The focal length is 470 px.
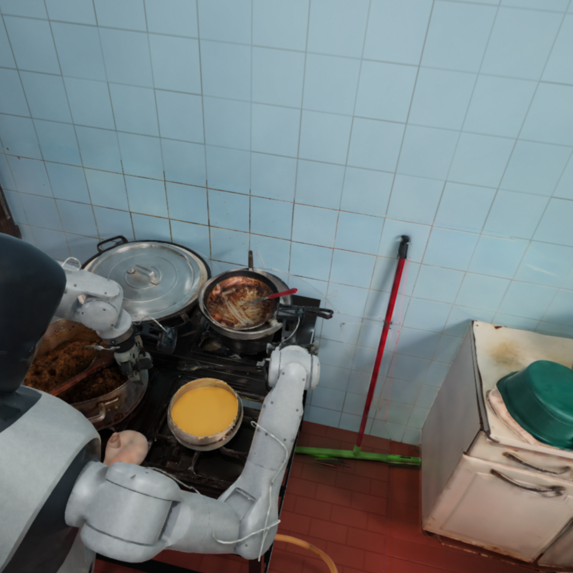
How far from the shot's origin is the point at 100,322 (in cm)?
101.6

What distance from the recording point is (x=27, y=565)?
73.6cm

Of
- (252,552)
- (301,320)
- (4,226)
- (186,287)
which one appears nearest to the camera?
(252,552)

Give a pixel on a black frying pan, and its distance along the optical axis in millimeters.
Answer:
[227, 309], 1495 millimeters

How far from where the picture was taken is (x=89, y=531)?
686 millimetres

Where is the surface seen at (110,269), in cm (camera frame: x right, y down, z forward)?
(-60.3, -5.8, 162.9)

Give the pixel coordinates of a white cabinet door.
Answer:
(490,492)

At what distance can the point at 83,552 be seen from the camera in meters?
0.961

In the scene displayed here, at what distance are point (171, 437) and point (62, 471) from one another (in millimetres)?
608

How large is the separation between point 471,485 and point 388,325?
1.933 feet

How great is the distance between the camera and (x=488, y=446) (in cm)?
140.3

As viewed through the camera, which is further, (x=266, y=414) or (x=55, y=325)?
(x=55, y=325)

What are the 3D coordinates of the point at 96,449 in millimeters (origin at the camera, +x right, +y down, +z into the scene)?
(-313, 268, 781)

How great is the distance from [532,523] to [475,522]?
18.4 cm

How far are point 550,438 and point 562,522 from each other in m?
0.476

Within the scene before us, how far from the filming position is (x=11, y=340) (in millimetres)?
625

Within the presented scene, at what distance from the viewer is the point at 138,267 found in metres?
1.602

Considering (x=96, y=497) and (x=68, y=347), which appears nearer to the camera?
(x=96, y=497)

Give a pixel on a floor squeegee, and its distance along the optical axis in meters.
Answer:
[412,462], 2.130 meters

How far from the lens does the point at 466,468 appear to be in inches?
58.46

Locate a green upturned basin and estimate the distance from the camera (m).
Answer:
(562,395), 1.331 m
